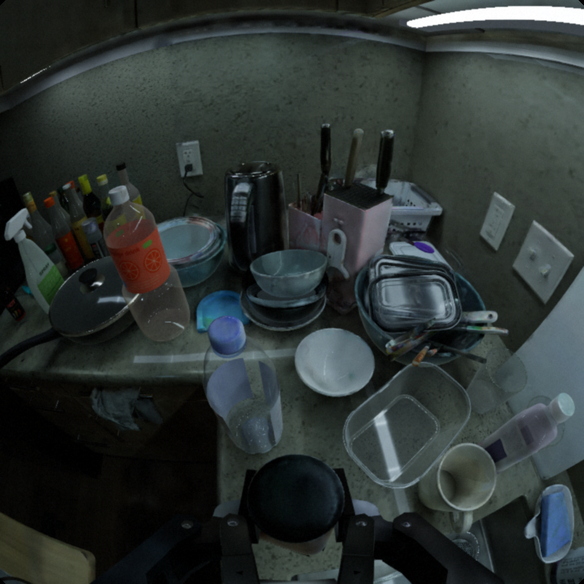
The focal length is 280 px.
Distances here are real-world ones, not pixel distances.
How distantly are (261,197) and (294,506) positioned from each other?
546mm

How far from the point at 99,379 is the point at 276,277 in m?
0.410

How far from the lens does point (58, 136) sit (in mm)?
600

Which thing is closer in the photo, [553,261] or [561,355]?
[561,355]

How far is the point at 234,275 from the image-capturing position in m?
0.677

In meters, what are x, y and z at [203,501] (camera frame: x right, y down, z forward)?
(-0.374, 0.884, 0.919)

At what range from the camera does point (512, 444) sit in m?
0.232

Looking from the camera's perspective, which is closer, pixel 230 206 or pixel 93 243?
pixel 230 206

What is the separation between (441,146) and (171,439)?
48.50 inches

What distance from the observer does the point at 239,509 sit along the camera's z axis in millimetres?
98

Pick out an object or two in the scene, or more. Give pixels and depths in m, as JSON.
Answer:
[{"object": "peeler", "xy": [334, 260], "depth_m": 0.539}, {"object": "clear container", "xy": [409, 442], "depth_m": 0.373}, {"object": "black kitchen appliance", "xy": [268, 233], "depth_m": 0.611}, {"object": "large clear bottle", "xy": [162, 318], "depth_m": 0.475}]

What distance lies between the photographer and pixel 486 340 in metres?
0.515

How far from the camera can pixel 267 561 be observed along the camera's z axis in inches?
9.78

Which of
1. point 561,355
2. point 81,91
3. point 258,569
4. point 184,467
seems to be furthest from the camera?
point 184,467

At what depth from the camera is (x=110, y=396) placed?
490 millimetres

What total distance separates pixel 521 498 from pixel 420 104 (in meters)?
1.051

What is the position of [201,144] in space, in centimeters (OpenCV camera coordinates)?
(-27.3, -44.6, 74.5)

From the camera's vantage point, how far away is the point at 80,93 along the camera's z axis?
0.535 meters
